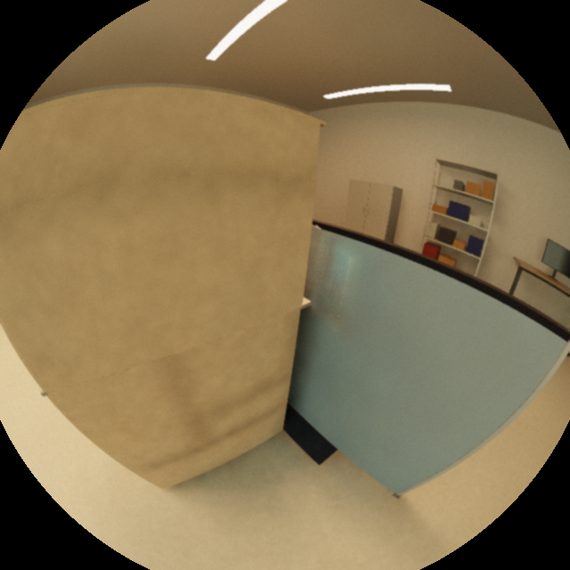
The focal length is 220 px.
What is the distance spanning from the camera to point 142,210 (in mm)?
234

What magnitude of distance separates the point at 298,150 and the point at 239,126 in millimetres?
128

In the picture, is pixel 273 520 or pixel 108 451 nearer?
pixel 108 451

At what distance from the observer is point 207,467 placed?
1.955ft

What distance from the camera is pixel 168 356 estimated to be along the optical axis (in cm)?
34.4

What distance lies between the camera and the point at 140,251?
9.96 inches

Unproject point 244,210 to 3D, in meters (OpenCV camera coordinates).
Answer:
(-0.066, -0.121, 0.335)

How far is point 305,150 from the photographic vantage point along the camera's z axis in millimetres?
359

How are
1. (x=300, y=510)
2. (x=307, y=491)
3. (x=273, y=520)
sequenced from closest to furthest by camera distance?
(x=273, y=520)
(x=300, y=510)
(x=307, y=491)

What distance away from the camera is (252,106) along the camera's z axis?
260 mm

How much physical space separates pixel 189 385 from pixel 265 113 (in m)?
0.539

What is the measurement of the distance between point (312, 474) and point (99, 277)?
3.144 ft

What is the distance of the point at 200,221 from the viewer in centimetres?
29.6

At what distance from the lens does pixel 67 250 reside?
178 mm

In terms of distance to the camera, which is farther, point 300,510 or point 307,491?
point 307,491

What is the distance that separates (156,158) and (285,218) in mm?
249

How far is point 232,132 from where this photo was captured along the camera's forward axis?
26.4 centimetres

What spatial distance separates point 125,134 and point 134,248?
0.516ft

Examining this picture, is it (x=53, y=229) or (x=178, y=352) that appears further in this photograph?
(x=178, y=352)

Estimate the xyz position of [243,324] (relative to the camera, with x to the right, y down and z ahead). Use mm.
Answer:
(-85, 81, 434)

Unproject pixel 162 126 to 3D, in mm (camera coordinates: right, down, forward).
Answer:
(-161, -209, 200)

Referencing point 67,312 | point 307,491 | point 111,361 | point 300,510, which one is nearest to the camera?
point 67,312

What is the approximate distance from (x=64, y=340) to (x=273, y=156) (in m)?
0.458
